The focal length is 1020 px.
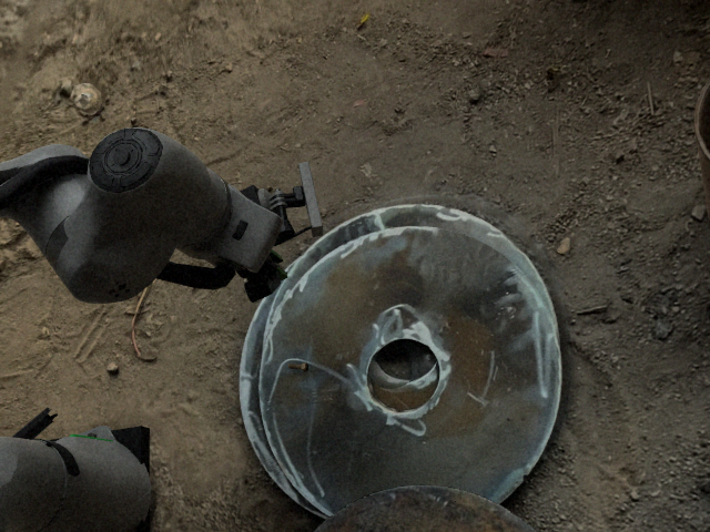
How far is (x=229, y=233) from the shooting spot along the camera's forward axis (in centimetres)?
104.3

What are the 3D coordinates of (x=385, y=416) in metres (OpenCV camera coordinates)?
(0.036, 0.178, 1.211)

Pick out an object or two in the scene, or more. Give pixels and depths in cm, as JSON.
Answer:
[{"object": "ground disc", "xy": [384, 215], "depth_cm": 129.3}, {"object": "stone", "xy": [83, 101], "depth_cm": 156.1}]

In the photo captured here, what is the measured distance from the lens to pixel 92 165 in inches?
37.09

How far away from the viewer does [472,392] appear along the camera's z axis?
1187mm

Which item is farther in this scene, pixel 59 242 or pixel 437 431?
pixel 437 431

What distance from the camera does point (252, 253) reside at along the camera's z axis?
1038mm

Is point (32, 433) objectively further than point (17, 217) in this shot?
Yes

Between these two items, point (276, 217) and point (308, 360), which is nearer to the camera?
point (276, 217)

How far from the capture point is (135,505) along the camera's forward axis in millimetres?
1299

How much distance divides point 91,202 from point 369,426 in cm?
45.0

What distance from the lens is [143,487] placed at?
4.309 feet

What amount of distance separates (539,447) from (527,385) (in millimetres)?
72

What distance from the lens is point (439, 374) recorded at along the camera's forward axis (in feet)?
3.967

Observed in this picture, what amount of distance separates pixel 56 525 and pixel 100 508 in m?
0.067

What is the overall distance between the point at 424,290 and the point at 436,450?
193 millimetres

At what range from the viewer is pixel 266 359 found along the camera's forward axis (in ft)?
4.208

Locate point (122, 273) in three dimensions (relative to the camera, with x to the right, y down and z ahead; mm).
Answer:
(-220, 7, 968)
